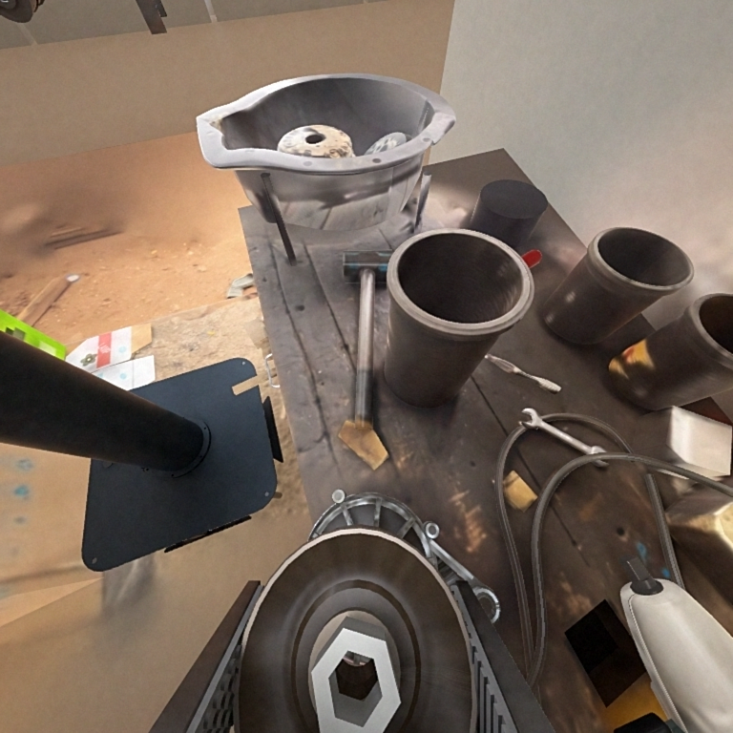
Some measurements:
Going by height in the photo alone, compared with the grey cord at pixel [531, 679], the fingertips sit higher.
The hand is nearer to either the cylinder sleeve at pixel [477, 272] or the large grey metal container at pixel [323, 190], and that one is the cylinder sleeve.
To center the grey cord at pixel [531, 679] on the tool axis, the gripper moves 14.8 centimeters right and 17.6 centimeters down.
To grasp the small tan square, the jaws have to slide right.
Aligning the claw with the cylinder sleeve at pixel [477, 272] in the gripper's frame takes 11.7 centimeters right and 19.4 centimeters up.
